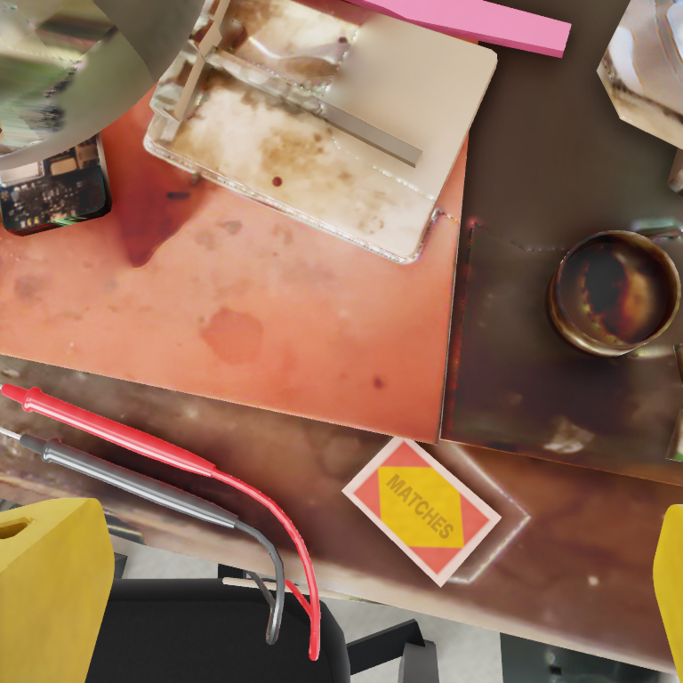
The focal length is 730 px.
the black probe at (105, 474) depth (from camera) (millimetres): 298
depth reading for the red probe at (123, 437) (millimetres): 299
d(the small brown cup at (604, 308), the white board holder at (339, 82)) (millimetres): 136
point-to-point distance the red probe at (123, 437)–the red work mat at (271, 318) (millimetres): 79
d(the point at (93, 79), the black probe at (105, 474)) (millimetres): 204
